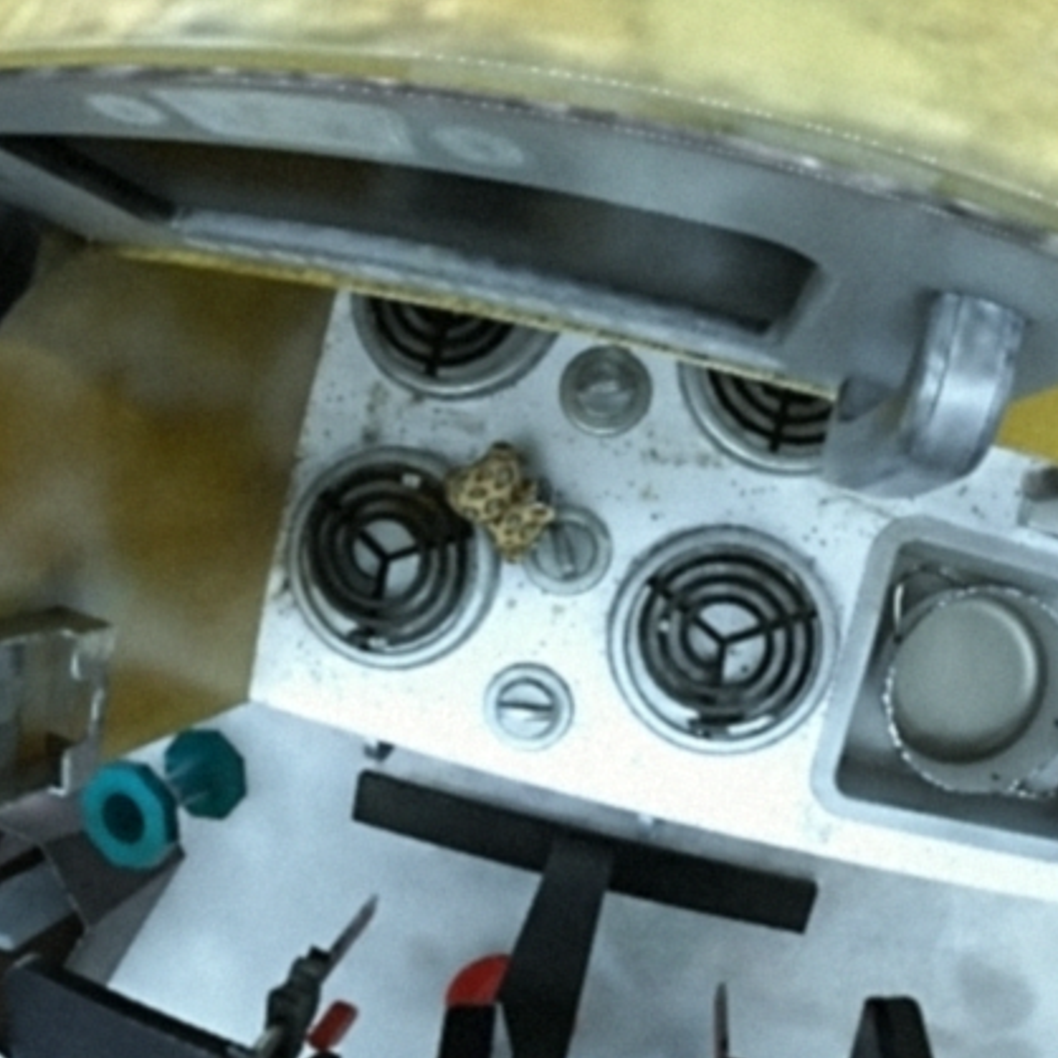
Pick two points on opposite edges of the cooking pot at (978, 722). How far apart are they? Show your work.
True size ≈ 13.1 cm
Opposite edges: (963, 791), (995, 584)
Size in the image = sqrt((995 - 963)^2 + (791 - 584)^2) = 209 px
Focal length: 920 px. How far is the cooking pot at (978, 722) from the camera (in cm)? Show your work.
Distance = focal length * true size / size in the image = 920 * 13.1 / 209 = 57.7 cm
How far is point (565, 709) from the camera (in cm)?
53.3
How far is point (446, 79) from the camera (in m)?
0.11
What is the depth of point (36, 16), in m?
0.10
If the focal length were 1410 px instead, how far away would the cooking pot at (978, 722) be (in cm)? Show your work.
Distance = focal length * true size / size in the image = 1410 * 13.1 / 209 = 88.4 cm
